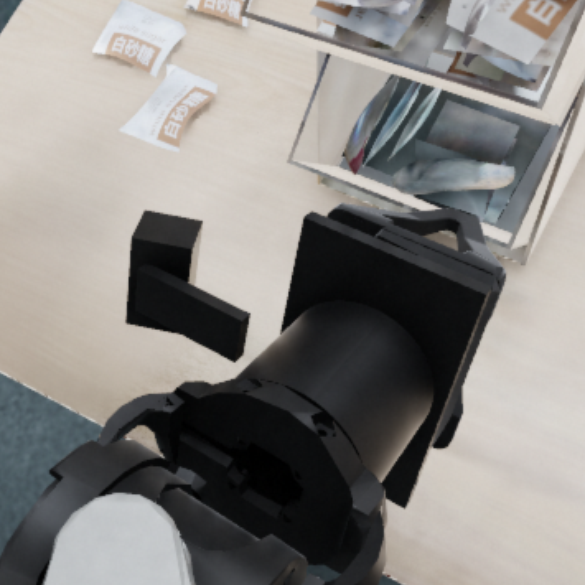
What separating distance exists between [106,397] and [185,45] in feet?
0.87

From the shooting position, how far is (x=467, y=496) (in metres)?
0.44

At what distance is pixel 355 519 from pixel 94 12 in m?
0.51

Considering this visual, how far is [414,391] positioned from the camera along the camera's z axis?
0.27 meters

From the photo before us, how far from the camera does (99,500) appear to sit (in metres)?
0.18

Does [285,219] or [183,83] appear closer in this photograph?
[285,219]

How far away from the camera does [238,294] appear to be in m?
0.51

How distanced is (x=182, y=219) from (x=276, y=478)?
0.12 meters

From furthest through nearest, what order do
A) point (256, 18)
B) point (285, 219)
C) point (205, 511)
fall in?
point (285, 219)
point (256, 18)
point (205, 511)

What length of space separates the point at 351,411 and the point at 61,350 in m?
0.32

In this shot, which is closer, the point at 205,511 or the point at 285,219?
the point at 205,511

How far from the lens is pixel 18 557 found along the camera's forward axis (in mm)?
184

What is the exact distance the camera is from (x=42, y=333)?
1.705 feet

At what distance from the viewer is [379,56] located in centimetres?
31.7

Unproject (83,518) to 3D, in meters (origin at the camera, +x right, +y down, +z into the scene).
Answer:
(-0.046, 0.049, 0.174)

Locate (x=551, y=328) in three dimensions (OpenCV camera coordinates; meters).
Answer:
(0.143, 0.020, 0.470)

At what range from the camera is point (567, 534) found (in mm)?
431
